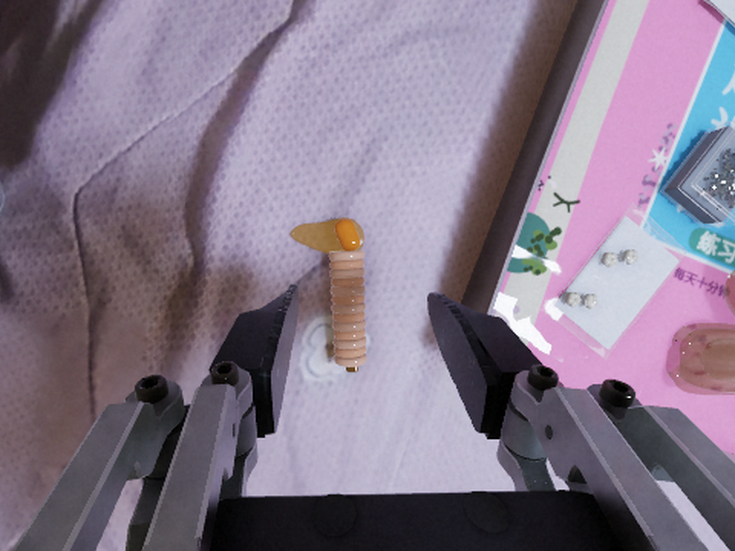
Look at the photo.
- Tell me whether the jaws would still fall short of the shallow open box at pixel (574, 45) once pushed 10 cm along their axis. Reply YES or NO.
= NO
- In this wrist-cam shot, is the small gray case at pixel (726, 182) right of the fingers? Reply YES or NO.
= YES
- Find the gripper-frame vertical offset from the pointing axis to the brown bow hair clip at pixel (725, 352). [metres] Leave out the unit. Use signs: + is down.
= 0.048
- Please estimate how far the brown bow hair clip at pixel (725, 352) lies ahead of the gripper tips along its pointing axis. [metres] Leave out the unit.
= 0.028
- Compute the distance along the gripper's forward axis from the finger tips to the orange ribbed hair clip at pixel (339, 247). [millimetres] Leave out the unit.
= 48
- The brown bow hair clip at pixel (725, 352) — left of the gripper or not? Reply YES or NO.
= NO
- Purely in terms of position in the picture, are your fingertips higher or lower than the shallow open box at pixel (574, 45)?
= lower
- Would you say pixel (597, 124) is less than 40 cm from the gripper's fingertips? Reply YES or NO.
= YES
